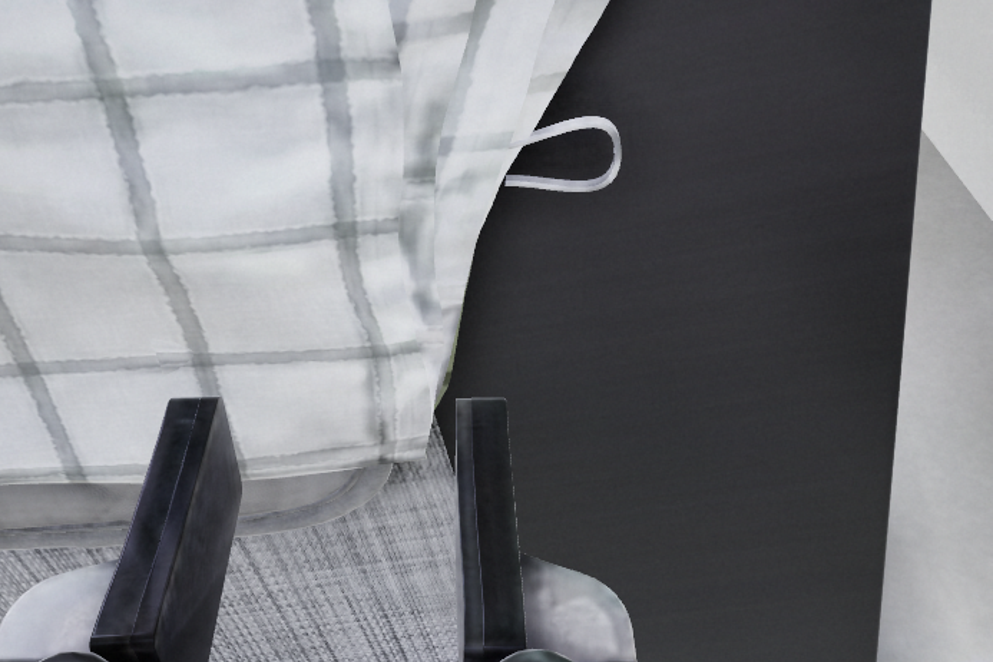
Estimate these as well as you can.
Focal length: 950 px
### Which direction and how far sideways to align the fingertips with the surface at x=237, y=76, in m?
Left by 0.021 m

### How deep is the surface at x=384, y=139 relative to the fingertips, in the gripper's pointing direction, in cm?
5.9 cm

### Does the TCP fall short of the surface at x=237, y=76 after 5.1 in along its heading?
No

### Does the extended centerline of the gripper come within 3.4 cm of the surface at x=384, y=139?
Yes

